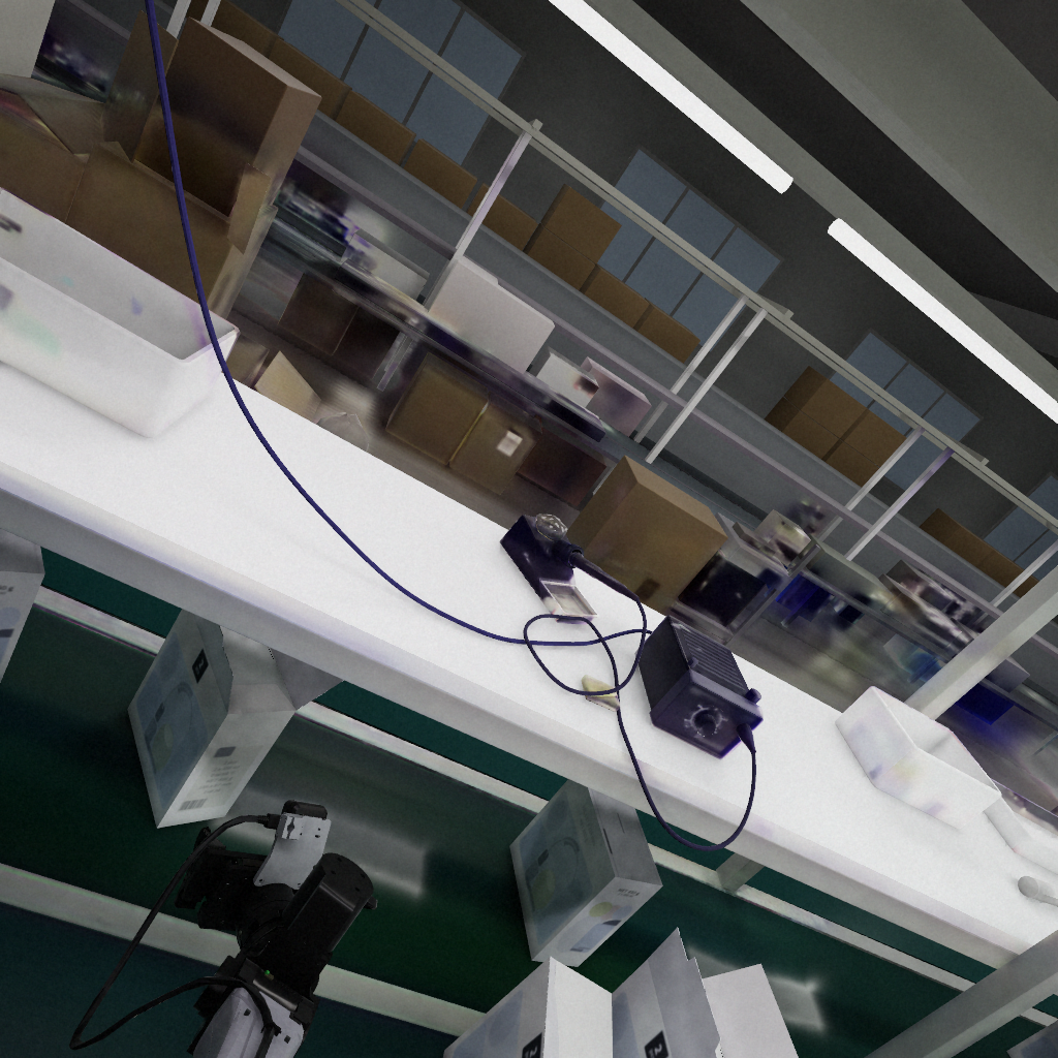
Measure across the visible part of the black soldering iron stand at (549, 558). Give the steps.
Real size ≈ 16.9 cm
Edges: (519, 516), (594, 620)
Size in pixels = √((594 − 519)² + (620 − 516)²) = 128 px
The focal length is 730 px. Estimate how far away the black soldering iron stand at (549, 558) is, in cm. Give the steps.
Depth = focal length × real size ÷ size in pixels = 730 × 16.9 ÷ 128 = 96.4 cm
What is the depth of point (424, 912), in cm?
102.9
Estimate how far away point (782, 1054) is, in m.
0.826
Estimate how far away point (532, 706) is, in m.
0.743
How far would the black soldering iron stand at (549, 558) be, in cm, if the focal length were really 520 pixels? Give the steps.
Depth = focal length × real size ÷ size in pixels = 520 × 16.9 ÷ 128 = 68.7 cm
